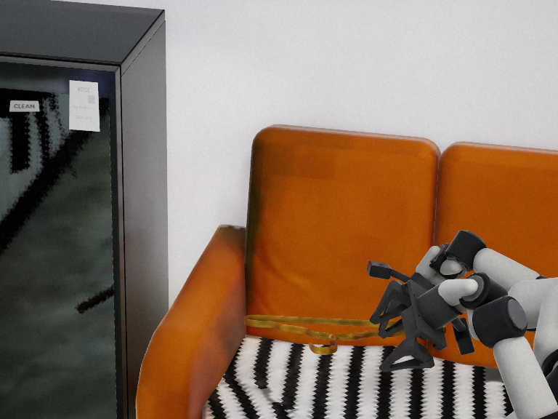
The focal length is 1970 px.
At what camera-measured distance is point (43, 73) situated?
392.0cm

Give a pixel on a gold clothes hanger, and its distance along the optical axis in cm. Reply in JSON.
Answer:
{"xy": [261, 318], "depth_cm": 397.8}

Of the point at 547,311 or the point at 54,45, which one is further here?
the point at 54,45

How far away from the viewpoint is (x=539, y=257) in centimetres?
414.5

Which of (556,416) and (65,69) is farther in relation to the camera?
(65,69)

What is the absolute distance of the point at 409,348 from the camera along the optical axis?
9.531ft

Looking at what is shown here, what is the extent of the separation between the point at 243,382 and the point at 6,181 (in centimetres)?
64.1

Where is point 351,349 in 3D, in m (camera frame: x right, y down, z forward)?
(0.155, 0.299, 4.211)

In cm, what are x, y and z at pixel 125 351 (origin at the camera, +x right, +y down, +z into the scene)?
(-32.7, 30.2, 418.5)

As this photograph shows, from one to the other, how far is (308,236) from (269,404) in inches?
16.60

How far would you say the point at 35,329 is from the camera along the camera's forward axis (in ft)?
13.692

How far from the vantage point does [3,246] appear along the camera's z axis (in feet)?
13.468

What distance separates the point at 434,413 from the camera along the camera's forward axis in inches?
154.85

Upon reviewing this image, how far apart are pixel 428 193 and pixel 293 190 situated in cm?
29.1

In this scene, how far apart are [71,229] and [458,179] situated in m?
0.820

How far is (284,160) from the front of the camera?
4.230m

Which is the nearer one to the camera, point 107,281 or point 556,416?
point 556,416

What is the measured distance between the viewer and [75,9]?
4.224 meters
